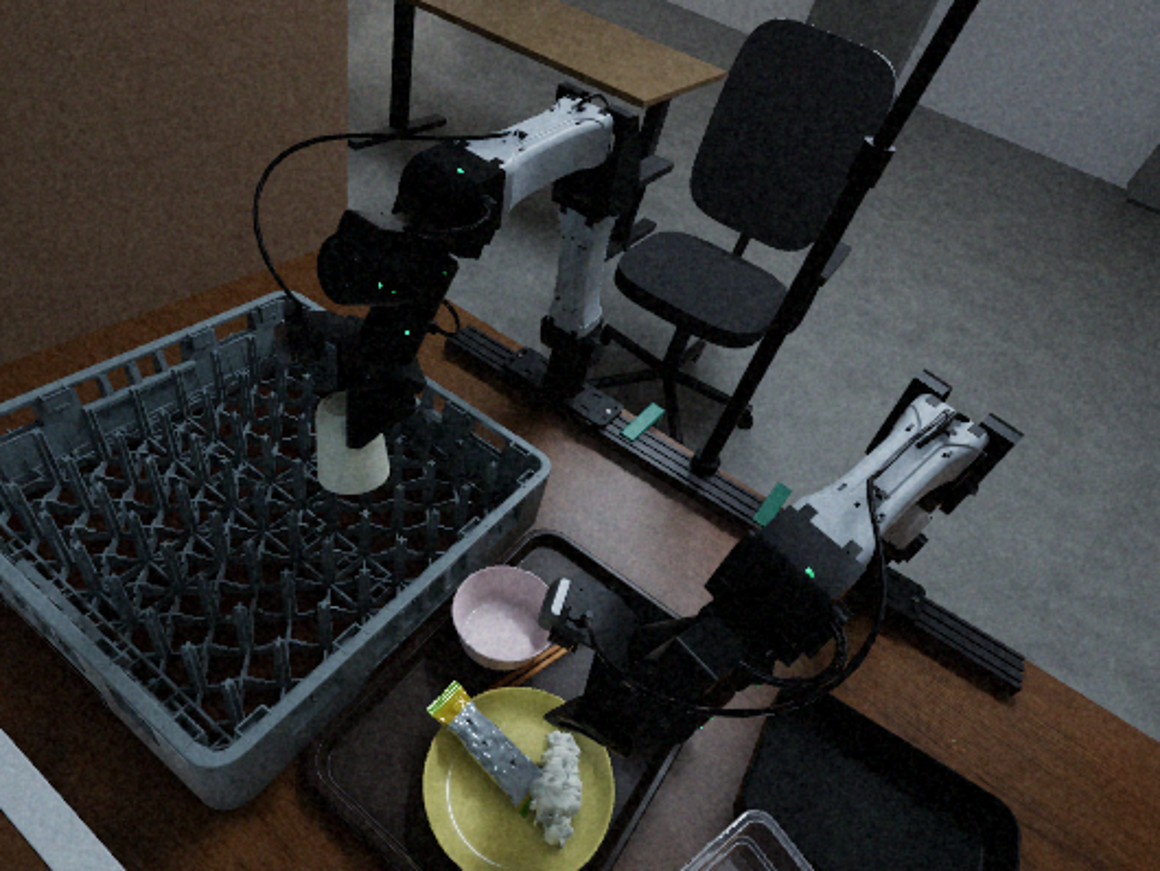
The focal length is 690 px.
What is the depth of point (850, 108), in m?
1.870
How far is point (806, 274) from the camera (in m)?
0.808
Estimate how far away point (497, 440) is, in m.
1.026
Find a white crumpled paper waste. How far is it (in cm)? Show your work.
Position in the image: (552, 793)
Opposite edges: (555, 731), (555, 844)
Size in the image = 844 - 731 = 113 px
Physical size: about 10.4 cm
Distance from the camera = focal length * physical size / size in the image = 690 * 10.4 / 113 = 63.5 cm
